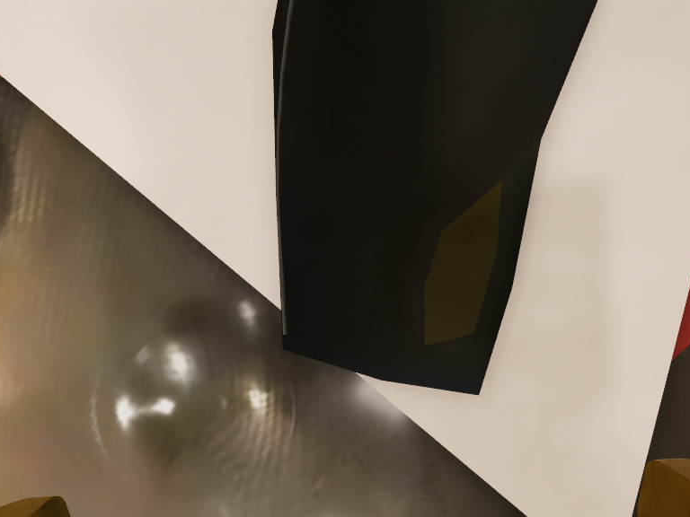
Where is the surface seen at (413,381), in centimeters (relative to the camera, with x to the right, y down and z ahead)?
(2.0, 3.7, 16.2)

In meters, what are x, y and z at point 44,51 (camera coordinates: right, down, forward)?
(-0.093, -0.064, 0.165)

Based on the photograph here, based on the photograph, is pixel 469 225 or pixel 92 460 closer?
pixel 469 225

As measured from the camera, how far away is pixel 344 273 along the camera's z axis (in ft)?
0.526

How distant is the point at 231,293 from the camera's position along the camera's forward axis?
0.184 meters

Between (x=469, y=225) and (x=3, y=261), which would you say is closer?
(x=469, y=225)

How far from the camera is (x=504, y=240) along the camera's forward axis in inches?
6.24

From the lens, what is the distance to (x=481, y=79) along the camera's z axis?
15.6 centimetres

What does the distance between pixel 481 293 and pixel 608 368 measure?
0.046 meters

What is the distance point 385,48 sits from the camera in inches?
6.14

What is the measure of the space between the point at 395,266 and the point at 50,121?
128 millimetres

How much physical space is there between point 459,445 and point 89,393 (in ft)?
0.418

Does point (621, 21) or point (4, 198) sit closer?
point (621, 21)

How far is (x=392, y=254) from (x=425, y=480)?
0.272ft

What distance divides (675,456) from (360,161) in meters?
0.152

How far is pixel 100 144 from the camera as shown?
6.54 inches

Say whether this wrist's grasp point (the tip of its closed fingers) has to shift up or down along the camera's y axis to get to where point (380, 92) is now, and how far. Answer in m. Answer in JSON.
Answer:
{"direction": "up", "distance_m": 0.089}

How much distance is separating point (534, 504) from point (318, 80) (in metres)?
0.144

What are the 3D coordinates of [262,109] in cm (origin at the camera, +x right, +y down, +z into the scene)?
(-2.5, -4.5, 16.4)

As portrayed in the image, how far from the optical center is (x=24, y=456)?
0.624 ft

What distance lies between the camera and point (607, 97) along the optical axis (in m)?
0.161

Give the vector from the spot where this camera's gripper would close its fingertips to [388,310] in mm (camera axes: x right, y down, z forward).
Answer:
(11, -25, 71)

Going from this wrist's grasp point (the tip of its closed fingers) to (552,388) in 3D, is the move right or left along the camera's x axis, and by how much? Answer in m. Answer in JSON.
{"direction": "right", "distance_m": 0.061}

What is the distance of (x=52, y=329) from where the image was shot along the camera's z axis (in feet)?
0.613

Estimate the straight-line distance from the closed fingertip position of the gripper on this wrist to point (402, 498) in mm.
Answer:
108
